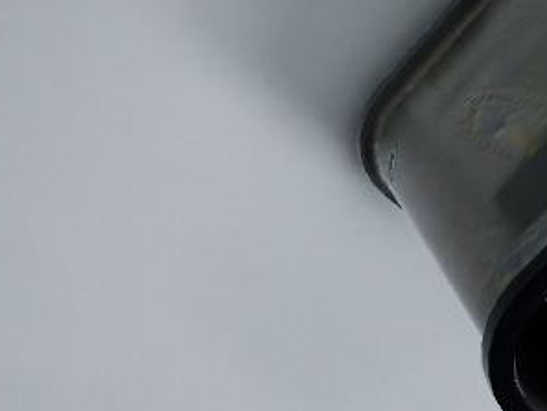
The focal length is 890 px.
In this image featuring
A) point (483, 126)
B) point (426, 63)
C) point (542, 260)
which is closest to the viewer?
point (542, 260)

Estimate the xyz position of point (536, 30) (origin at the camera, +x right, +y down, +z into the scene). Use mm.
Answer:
(66, -44, 229)

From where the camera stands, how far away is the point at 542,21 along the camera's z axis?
23.0cm

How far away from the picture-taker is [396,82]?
0.27 meters

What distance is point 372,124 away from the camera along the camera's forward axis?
0.908ft

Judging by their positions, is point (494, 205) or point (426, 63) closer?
point (494, 205)

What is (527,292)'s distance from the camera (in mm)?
161

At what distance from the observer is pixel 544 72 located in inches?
8.35

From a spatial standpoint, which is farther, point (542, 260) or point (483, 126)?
point (483, 126)

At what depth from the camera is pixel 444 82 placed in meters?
0.26

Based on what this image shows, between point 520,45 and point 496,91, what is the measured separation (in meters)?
0.01

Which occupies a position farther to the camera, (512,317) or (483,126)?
(483,126)

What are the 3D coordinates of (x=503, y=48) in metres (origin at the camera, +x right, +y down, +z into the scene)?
(0.060, -0.041, 0.238)

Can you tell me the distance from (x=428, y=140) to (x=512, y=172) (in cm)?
4.8

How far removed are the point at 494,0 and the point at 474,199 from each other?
0.09 meters

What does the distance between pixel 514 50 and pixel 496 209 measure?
5.9 cm

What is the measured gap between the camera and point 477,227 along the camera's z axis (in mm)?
194

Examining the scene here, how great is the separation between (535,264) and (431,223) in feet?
0.19

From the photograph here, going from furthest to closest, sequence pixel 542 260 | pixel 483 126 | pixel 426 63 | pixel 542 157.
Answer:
pixel 426 63 → pixel 483 126 → pixel 542 157 → pixel 542 260

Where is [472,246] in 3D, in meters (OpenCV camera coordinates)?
(0.042, 0.009, 0.193)

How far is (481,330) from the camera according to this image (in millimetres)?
187

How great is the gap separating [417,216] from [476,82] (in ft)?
0.13

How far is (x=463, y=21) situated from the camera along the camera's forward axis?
268 mm
